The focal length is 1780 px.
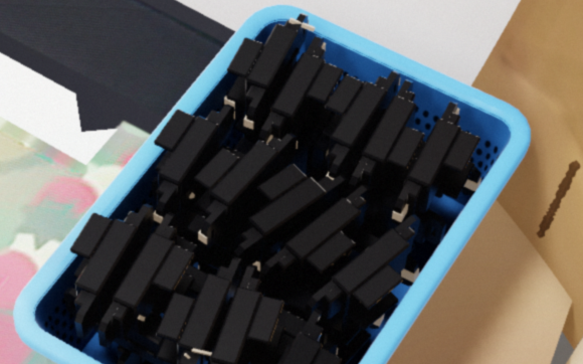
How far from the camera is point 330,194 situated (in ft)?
3.138

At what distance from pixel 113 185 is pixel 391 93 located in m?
0.165

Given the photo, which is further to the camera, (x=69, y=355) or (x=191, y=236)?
(x=191, y=236)

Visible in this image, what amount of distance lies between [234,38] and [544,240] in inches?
8.41

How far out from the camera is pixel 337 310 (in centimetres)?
93.0

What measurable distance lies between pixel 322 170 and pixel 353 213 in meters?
0.080

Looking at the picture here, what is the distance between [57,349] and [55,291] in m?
0.044

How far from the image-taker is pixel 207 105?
101.5 cm

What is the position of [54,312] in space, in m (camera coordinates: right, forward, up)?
(-0.127, 0.950, -0.070)

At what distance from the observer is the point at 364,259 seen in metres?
0.922

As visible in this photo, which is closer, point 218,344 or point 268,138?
point 218,344

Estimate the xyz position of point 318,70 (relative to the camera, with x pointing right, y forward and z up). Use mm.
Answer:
(15, 991, 62)

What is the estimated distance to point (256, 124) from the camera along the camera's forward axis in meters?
0.994

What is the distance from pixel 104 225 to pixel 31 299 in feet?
0.179

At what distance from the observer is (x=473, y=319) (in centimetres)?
100.4

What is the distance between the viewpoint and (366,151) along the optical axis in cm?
96.1

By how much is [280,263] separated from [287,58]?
0.458 ft

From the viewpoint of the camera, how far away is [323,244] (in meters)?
0.927

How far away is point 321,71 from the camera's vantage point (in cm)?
99.0

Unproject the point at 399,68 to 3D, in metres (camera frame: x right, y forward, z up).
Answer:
(0.062, 1.014, 0.065)
